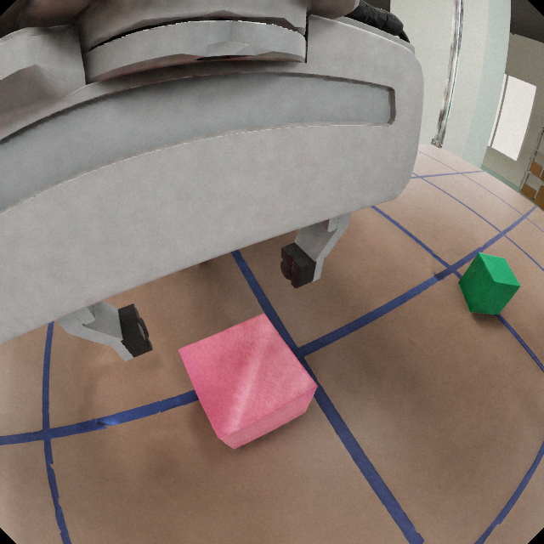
> The point at <376, 315> — depth? (in centimeters) Answer in JSON.
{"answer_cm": 23.4}
> The pink cube seen at <257, 385> — depth? (in centimeters) Answer in JSON.
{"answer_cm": 12.8}
> The green cube seen at <489, 278> — depth? (in centimeters) Answer in JSON.
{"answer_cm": 20.4}
> The point at <188, 44> — depth? (in centimeters) Answer in JSON.
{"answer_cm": 2.9}
> The point at <163, 261> — depth? (in centimeters) Answer in JSON.
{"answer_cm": 6.8}
> The point at <70, 181> — depth? (in centimeters) Answer in JSON.
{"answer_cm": 4.2}
> is the point at <399, 121> closer than 19 centimetres to the camera
Answer in JSON.
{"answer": true}
